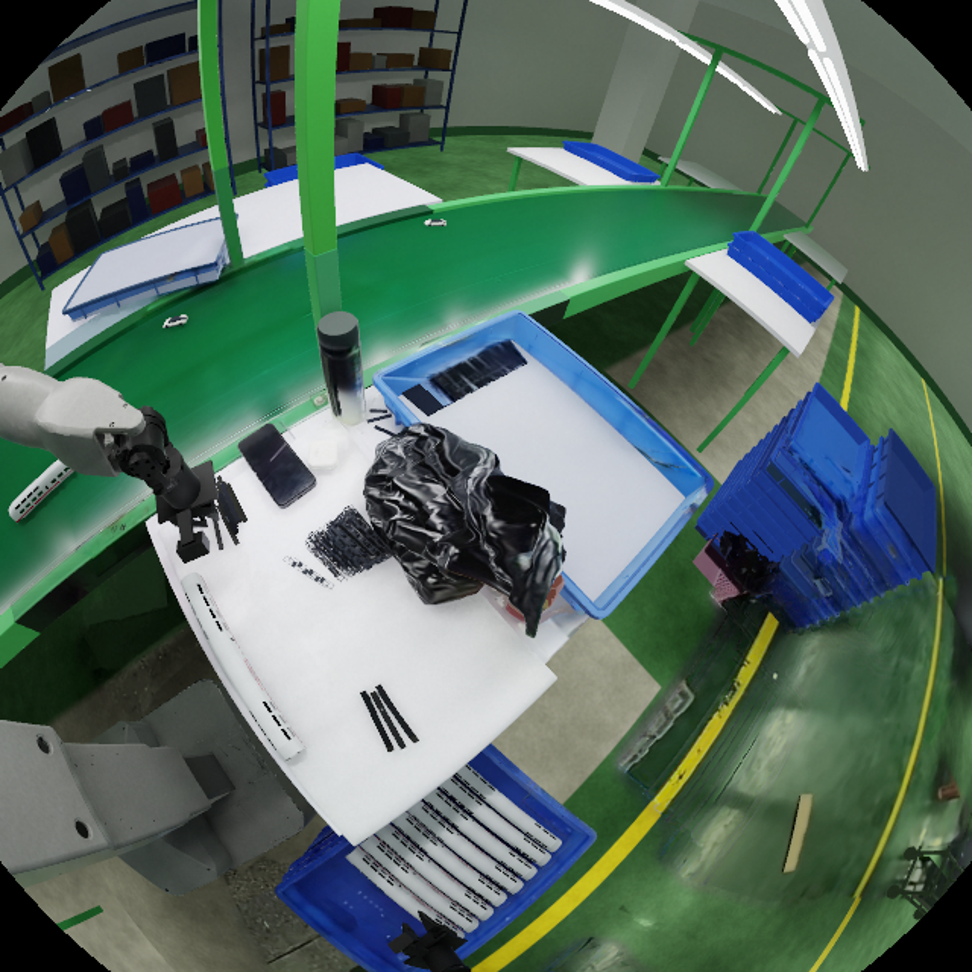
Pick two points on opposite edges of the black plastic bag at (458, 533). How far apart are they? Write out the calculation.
Actual span ≈ 23.4 cm
Opposite edges: (429, 605), (492, 451)
Span in pixels = √((492 − 429)² + (605 − 451)²) = 166 px
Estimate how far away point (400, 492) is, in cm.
57.8
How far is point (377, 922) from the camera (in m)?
0.509
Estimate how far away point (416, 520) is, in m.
0.550
